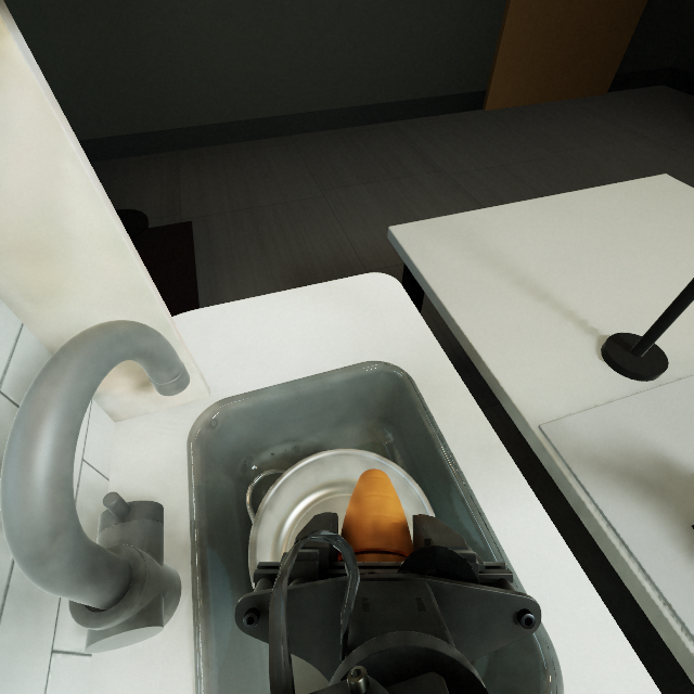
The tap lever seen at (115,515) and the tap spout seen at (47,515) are 7.7 centimeters apart.
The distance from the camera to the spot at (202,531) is 23.2 centimeters.
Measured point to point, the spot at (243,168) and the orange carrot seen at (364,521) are 195.8 centimeters apart.
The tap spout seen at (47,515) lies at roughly 13.0 centimeters from the camera.
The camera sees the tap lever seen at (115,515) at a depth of 19.9 centimeters.
